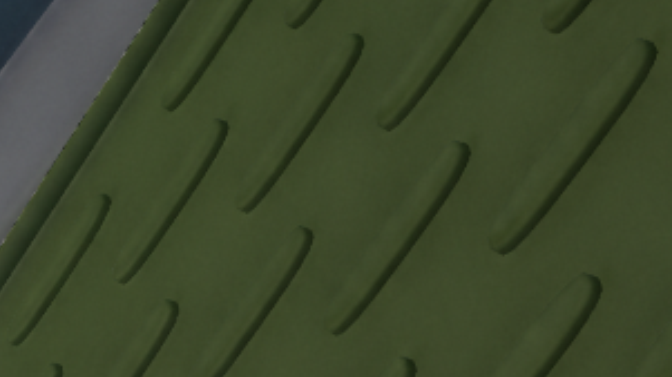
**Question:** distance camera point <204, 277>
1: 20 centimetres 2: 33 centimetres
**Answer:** 2

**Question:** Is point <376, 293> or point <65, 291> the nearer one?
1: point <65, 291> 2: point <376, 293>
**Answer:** 2

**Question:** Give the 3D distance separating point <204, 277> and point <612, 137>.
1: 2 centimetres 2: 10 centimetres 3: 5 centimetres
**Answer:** 2

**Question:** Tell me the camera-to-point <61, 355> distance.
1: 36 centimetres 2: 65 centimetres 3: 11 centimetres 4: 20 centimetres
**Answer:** 1

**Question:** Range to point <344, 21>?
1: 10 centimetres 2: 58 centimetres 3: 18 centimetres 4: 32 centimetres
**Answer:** 4

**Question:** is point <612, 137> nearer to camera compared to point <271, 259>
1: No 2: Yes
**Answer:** 2

